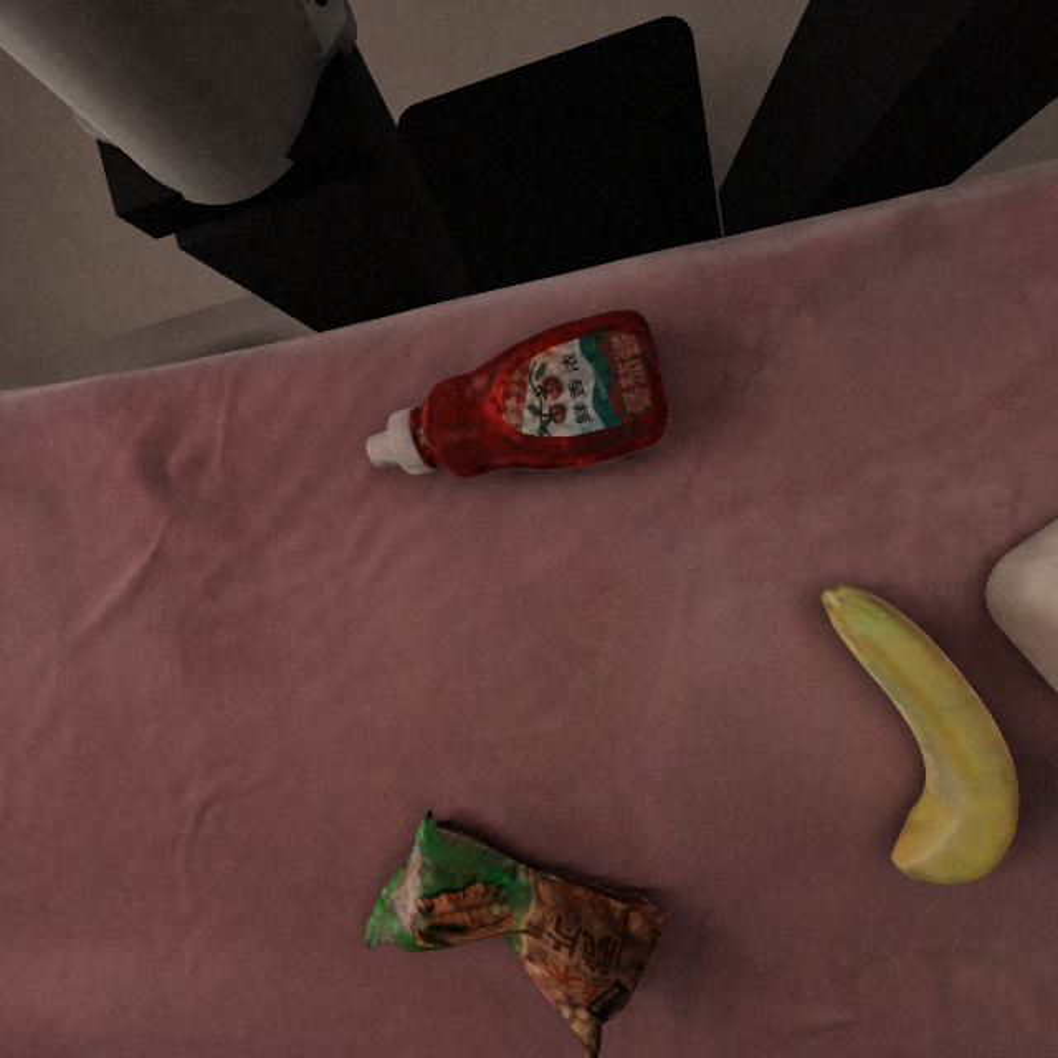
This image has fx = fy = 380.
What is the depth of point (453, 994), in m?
0.301
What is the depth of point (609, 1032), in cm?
28.7
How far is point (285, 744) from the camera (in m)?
0.296
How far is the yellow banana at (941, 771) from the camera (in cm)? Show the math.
Actual size ~ 15.6 cm
Edges: (898, 610), (971, 880)
Size in pixels = sqrt((971 - 898)**2 + (880 - 610)**2) = 280 px
Distance = focal length * actual size / size in pixels = 380 * 15.6 / 280 = 21.2 cm
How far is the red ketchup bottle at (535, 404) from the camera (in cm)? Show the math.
Actual size ~ 14.1 cm
Edges: (411, 435), (661, 373)
Size in pixels = sqrt((661 - 411)**2 + (435 - 373)**2) = 258 px
Distance = focal length * actual size / size in pixels = 380 * 14.1 / 258 = 20.8 cm
